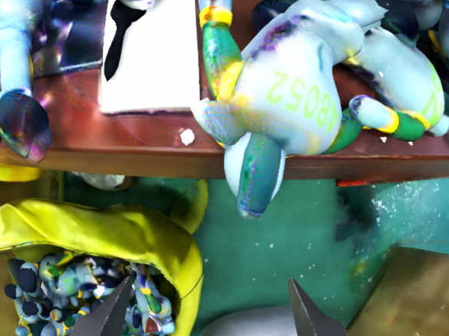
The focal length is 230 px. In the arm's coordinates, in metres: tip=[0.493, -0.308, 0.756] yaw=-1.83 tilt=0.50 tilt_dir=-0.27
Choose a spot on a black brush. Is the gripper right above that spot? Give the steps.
Black brush: at (128, 17)
Spot straight below the gripper: (213, 200)
Offset right in the picture ~ -0.093 m
Offset up in the picture ~ 0.223 m
Picture right, in the arm's axes = (cos(yaw), sin(yaw)) = (cos(-1.83), sin(-1.83)) = (-0.256, -0.967)
Picture up, in the arm's axes = (-sin(yaw), cos(yaw)) = (0.967, -0.256)
Move = offset right * picture right + offset up * picture up = -0.093 * (-0.256, -0.967) + 0.223 * (0.967, -0.256) = (0.239, 0.033) m
Target = tip + move = (0.493, -0.308) + (0.239, 0.033) = (0.732, -0.275) m
Length of the move = sqrt(0.239**2 + 0.033**2) = 0.241 m
Lined up (within 0.02 m)? 0.241 >= 0.02, so no
